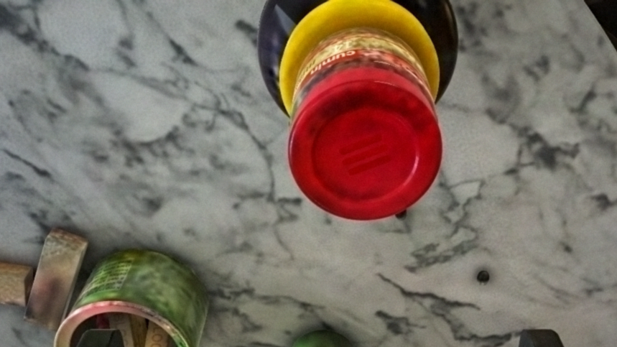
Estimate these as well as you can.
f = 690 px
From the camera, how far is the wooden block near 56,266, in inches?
Around 18 inches.
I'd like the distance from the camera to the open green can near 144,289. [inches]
The open green can near 144,289 sits about 17 inches away.
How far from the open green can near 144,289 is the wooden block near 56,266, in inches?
It comes to 3 inches.
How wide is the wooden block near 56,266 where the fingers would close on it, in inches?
1 inch, roughly.
